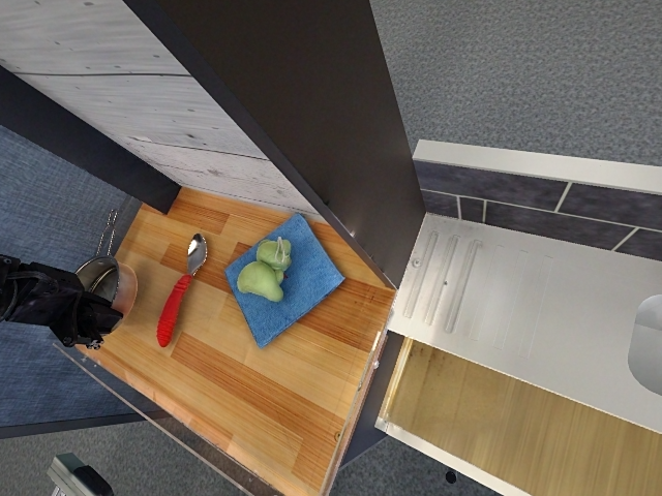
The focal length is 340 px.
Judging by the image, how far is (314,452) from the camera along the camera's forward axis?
305 mm

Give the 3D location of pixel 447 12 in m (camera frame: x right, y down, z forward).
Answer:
(0.406, -0.822, 1.202)

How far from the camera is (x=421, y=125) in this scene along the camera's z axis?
1086 millimetres

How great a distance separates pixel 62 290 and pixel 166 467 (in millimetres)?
956

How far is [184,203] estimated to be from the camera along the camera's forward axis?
1.554 ft

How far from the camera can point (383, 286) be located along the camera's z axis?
33.3 centimetres

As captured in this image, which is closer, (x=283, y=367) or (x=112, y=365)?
(x=283, y=367)

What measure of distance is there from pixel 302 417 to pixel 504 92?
108.1 cm

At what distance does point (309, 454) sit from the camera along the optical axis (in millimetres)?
306

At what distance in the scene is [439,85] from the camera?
1.11 meters

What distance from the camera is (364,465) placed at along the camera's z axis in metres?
0.82

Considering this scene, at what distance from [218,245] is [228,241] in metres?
0.01

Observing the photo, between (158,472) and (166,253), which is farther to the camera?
(158,472)

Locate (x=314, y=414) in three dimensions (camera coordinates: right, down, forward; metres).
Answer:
(-0.015, 0.153, 0.316)

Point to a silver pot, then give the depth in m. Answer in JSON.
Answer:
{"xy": [104, 283], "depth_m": 0.431}

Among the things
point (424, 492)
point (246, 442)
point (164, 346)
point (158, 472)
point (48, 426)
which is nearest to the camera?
point (246, 442)

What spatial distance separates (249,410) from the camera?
34.0 centimetres

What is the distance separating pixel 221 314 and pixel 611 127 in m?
1.05

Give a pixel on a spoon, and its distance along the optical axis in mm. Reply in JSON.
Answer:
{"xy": [164, 323], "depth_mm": 392}
